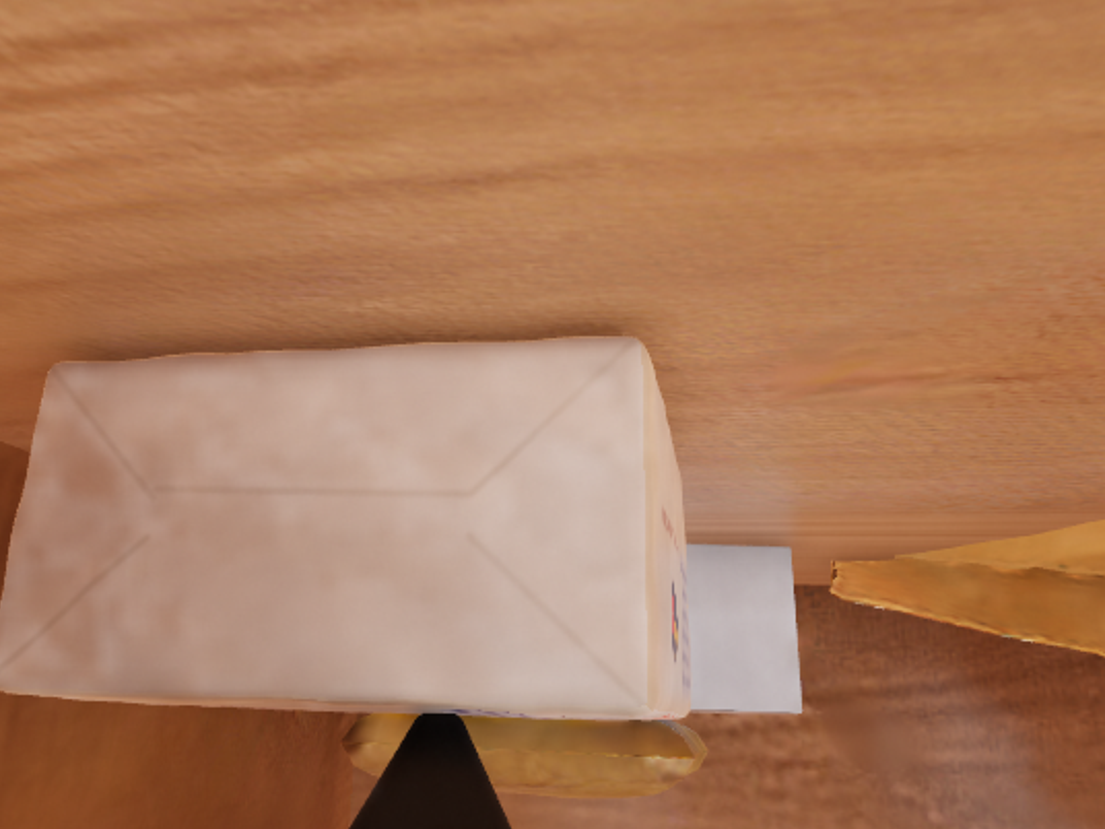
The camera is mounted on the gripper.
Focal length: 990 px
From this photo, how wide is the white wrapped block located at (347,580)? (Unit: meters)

Around 0.037 meters across.

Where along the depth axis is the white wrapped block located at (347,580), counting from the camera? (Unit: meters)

I'd say 0.098 meters.

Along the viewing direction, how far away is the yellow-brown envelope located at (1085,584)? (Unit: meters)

I'd estimate 0.210 meters.

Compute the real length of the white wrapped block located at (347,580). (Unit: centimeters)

Somewhere around 7.3 centimeters.

